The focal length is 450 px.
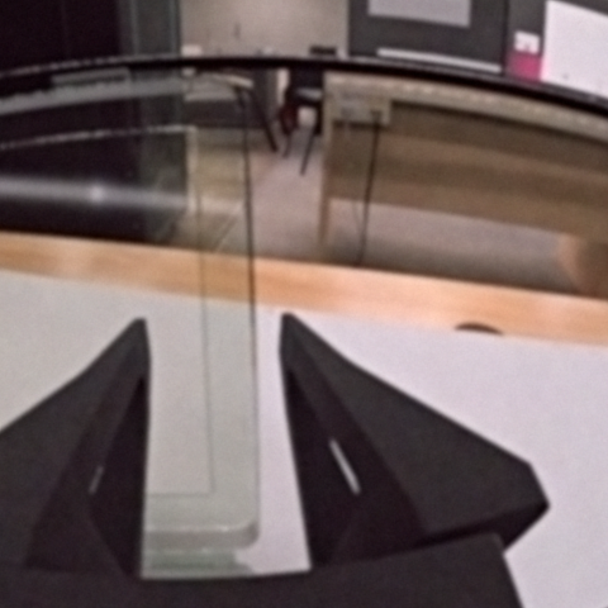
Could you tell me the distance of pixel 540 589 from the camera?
144 mm

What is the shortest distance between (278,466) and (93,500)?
4.61 inches

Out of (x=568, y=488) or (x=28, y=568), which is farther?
(x=568, y=488)

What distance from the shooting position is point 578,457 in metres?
0.201

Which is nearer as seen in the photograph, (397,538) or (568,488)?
(397,538)

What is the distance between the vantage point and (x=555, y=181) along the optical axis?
51.50 inches

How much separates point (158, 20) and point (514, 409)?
1.668m

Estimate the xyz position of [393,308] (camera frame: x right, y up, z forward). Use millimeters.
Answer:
(69, -4, 343)

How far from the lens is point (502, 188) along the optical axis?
135.3 cm

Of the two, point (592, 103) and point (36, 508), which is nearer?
point (36, 508)

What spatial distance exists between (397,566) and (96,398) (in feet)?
0.167

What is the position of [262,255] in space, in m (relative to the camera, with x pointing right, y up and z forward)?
(-0.166, 0.197, 1.818)

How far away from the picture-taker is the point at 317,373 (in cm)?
8.1

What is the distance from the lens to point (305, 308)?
335 millimetres

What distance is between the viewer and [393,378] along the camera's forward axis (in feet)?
0.811

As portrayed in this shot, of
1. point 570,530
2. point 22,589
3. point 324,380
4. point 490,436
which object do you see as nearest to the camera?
point 22,589

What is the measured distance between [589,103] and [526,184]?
1.726ft

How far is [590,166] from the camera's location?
4.122 feet

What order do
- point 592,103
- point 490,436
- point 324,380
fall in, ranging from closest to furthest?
point 324,380
point 490,436
point 592,103

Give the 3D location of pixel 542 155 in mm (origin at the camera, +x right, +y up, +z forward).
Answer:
(784, 455, 1270)

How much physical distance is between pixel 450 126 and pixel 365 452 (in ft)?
4.624

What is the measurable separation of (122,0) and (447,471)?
1487 millimetres

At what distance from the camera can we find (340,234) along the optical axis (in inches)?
79.74
